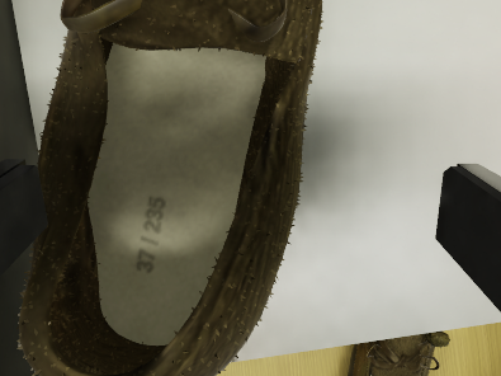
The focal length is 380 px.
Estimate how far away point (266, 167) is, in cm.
10.3
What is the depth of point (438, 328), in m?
0.167
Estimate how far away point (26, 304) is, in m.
0.101
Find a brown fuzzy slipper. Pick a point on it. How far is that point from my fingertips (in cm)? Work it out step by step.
Where the fingertips would meet: at (238, 198), depth ≈ 7.7 cm
Brown fuzzy slipper: at (168, 245), depth ≈ 15.2 cm
Ahead = object depth - fingertip depth = 15.2 - 7.7 = 7.5 cm
Right of the fingertips ≈ -2.7 cm
Down from the fingertips ≈ 2.8 cm
Total distance = sqrt(ahead^2 + right^2 + down^2) = sqrt(7.5^2 + (-2.7)^2 + 2.8^2) = 8.4 cm
